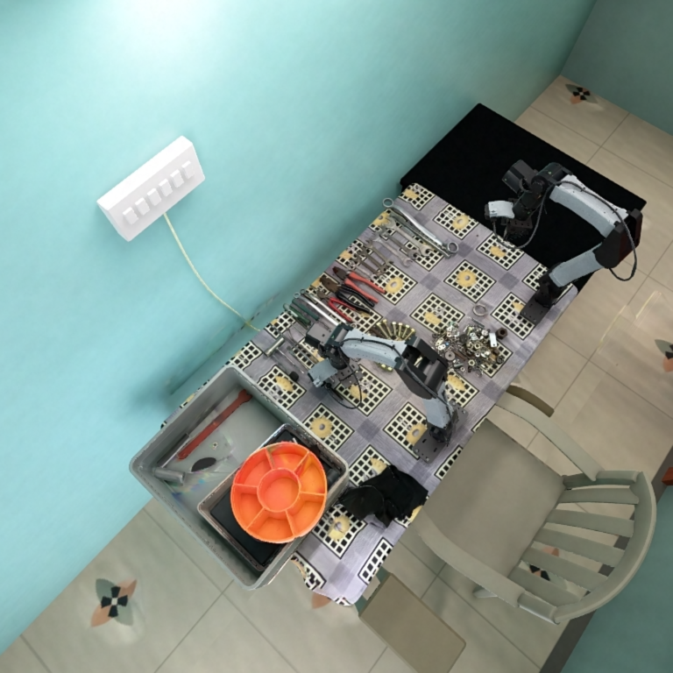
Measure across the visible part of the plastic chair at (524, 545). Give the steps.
Real size ≈ 52.2 cm
Edges: (489, 596), (588, 454)
Size in the image = √((588 - 489)² + (596 - 454)²) = 173 px
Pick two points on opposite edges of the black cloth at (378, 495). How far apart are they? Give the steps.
Real size ≈ 15.1 cm
Edges: (363, 481), (404, 519)
Size in the image = √((404 - 363)² + (519 - 481)²) = 56 px
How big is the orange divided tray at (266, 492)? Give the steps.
Real size ≈ 24.2 cm
Edges: (278, 442), (278, 543)
Size in the image = 543 - 442 = 101 px
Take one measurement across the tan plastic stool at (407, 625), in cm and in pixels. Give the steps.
Real size ≈ 16.5 cm
Edges: (388, 647), (427, 605)
Size in the image = √((427 - 388)² + (647 - 605)²) = 57 px
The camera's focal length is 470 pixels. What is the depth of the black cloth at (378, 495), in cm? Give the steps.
Distance = focal length · real size / size in the image = 470 · 15.1 / 56 = 126.7 cm
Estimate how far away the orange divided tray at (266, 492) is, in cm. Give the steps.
Distance = focal length · real size / size in the image = 470 · 24.2 / 101 = 112.6 cm
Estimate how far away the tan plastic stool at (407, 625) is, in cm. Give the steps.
Distance = focal length · real size / size in the image = 470 · 16.5 / 57 = 136.1 cm
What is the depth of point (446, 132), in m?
1.99
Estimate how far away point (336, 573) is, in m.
1.27
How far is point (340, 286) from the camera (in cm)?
160.0
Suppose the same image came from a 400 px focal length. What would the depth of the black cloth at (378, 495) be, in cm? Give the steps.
Distance = focal length · real size / size in the image = 400 · 15.1 / 56 = 107.9 cm
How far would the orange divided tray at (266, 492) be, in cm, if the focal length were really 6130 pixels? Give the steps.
Distance = focal length · real size / size in the image = 6130 · 24.2 / 101 = 1468.8 cm
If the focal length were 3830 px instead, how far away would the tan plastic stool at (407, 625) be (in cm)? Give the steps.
Distance = focal length · real size / size in the image = 3830 · 16.5 / 57 = 1108.7 cm
